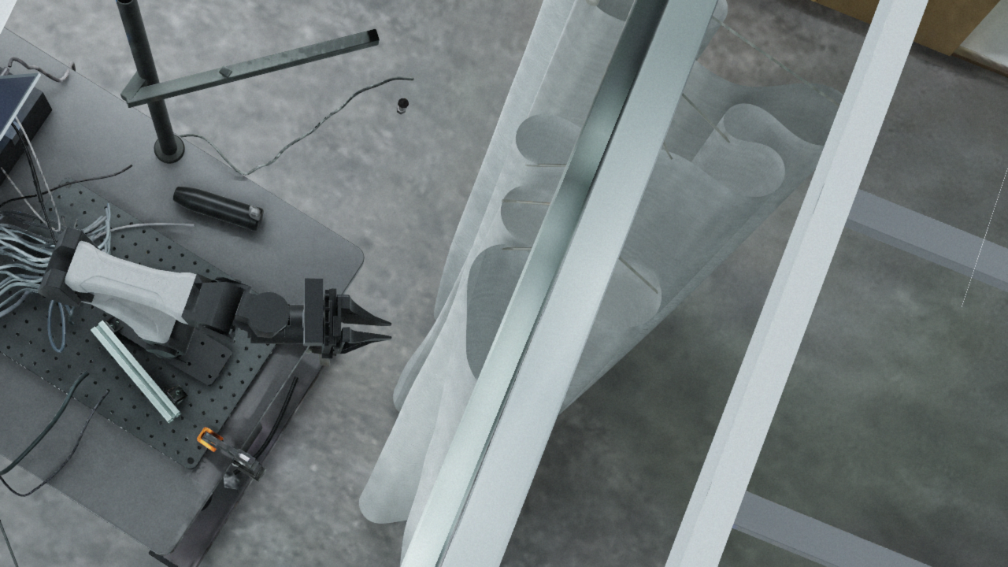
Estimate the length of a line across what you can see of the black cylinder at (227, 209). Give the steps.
True span ≈ 15.5 cm
Endpoints: (174, 192), (261, 220)
Apparent span = √((261 - 174)² + (220 - 192)²) = 91 px
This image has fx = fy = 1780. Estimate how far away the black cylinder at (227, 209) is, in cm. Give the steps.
Distance = focal length × true span / apparent span = 1780 × 15.5 / 91 = 303.2 cm
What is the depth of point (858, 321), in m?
4.025
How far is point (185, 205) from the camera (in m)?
2.978
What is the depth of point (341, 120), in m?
4.063
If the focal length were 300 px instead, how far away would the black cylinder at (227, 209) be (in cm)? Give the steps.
Distance = focal length × true span / apparent span = 300 × 15.5 / 91 = 51.1 cm
